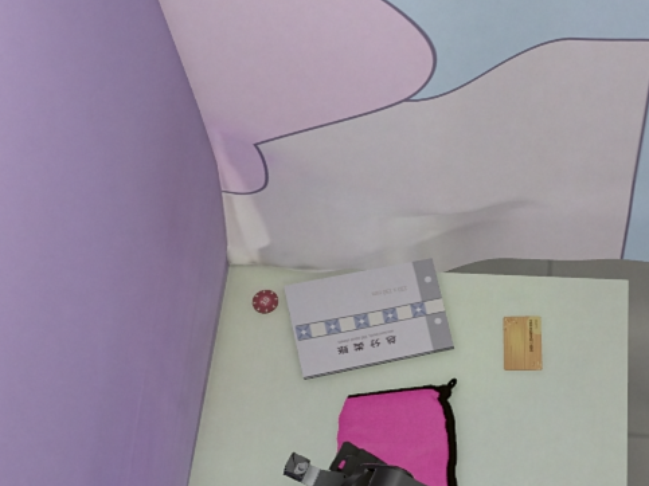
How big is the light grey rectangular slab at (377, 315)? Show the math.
True size ≈ 22.3 cm
Edges: (294, 332), (443, 302)
Apparent size = √((443 − 294)² + (332 − 302)²) = 152 px
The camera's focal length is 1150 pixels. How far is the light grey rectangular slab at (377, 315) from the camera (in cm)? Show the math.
Depth = focal length × true size / apparent size = 1150 × 22.3 / 152 = 168.7 cm
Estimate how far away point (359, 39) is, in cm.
128.9
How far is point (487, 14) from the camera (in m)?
1.30
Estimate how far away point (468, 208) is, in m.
1.62
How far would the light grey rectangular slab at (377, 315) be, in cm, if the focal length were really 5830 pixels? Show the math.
Depth = focal length × true size / apparent size = 5830 × 22.3 / 152 = 855.3 cm
